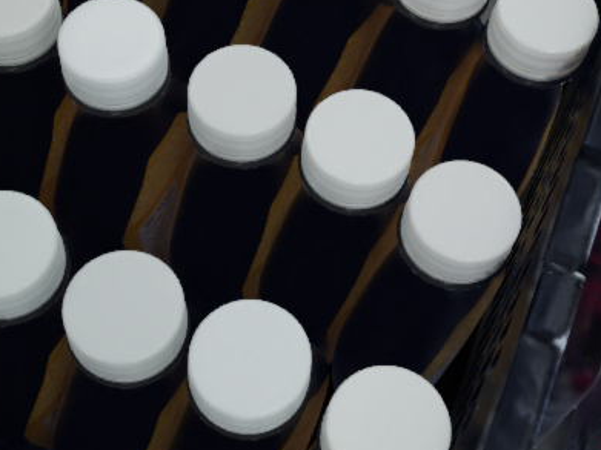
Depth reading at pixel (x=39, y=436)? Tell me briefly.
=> The z-distance from the camera to pixel (x=39, y=436) is 406 mm.
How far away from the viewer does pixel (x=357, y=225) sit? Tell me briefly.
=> Pixel (x=357, y=225) sits 384 mm from the camera.
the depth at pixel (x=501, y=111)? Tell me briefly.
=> Looking through the camera, pixel (x=501, y=111) is about 414 mm away.
